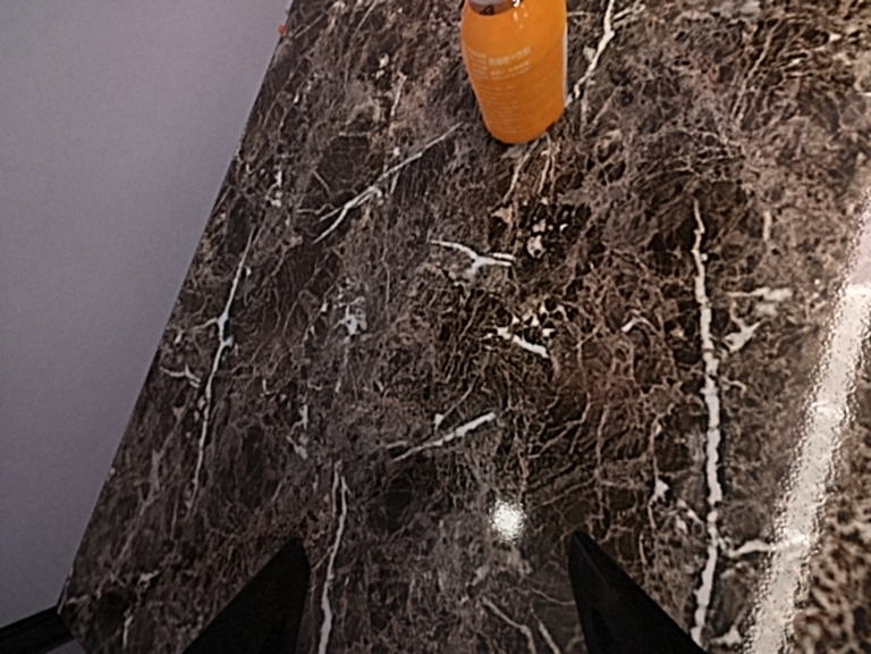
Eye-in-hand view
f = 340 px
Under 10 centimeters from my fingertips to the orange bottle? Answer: no
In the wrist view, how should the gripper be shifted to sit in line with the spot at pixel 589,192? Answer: 11.0 centimeters to the right; 8.6 centimeters up
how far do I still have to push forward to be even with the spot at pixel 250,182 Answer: around 35.5 centimeters
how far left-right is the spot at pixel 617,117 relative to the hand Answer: 13.1 centimeters to the right
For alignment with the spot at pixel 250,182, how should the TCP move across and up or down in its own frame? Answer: 20.4 centimeters to the left; 9.6 centimeters up
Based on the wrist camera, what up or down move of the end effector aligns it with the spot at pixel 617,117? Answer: 13.6 centimeters up
